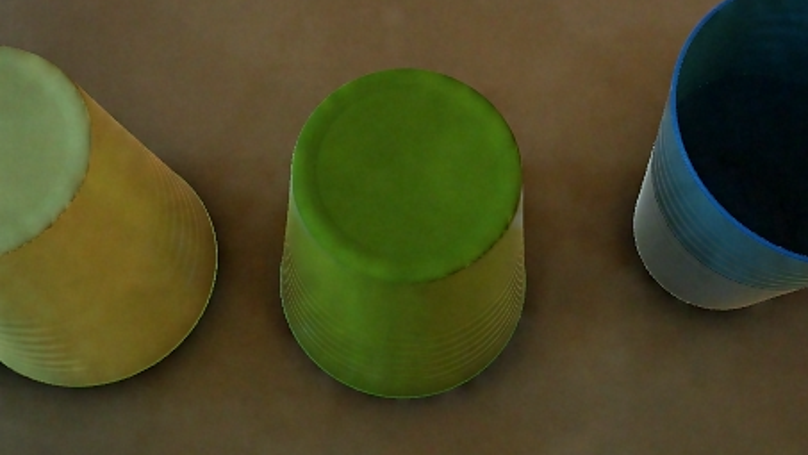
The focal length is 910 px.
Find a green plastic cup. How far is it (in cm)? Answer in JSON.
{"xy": [393, 150], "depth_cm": 20.7}
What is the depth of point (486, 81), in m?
0.307
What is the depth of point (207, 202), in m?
0.288
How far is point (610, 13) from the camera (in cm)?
31.8
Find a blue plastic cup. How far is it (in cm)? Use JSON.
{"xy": [776, 181], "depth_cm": 25.3}
